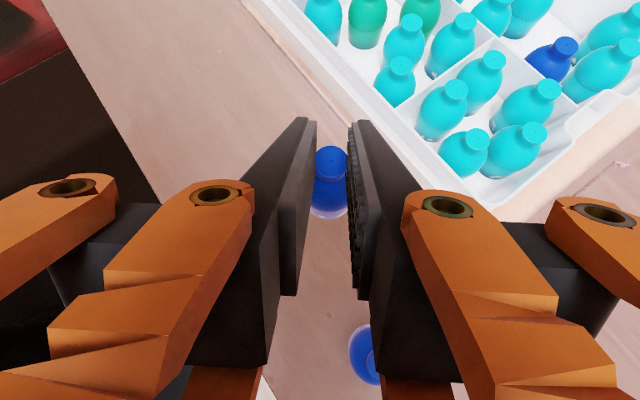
Q1. Based on this photo, what's the distance between the small blue container at 545,57 and the small teal container at 431,127?
(A) 140 millimeters (B) 75 millimeters
A1. B

Q2. Based on this photo, what's the distance between the surface at 548,120 and the surface at 88,120?
(A) 676 millimeters (B) 363 millimeters (C) 1256 millimeters
A2. A

Q3. Based on this photo, what's the distance between the surface at 402,263 and the surface at 48,235?
(A) 39 millimeters (B) 21 millimeters
A3. A

Q4. Based on this photo, what's the distance between the surface at 457,182 and the surface at 317,17?
(A) 133 millimeters (B) 229 millimeters (C) 77 millimeters
A4. A

Q5. What's the camera depth reading for the surface at 88,120?
(A) 555 millimeters (B) 261 millimeters
A5. A

Q6. How far is the small blue container at 545,57 from me, looking through this camera?
(A) 176 millimeters (B) 328 millimeters
A6. A

Q7. Compute the depth of the small teal container at 431,127 in camera coordinates.
(A) 45 millimeters (B) 372 millimeters (C) 183 millimeters (D) 90 millimeters
A7. C

Q8. Depth to the surface at 31,274, please.
(A) 30 millimeters (B) 47 millimeters
A8. A

